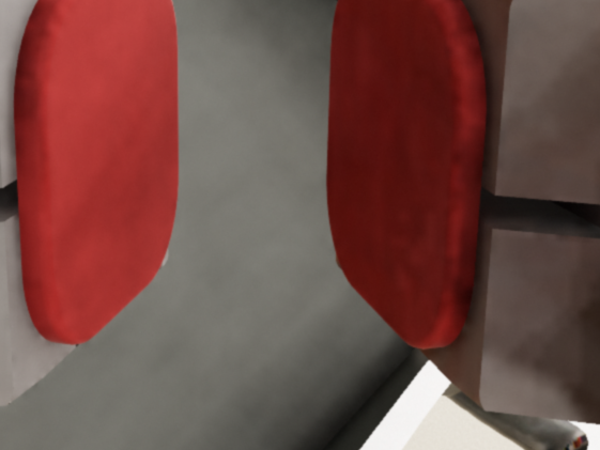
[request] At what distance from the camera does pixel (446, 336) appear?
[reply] around 11.3 cm
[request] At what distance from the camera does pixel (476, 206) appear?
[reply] around 10.7 cm
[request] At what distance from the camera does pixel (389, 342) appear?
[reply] around 40.7 cm
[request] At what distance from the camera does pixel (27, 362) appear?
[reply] around 11.1 cm
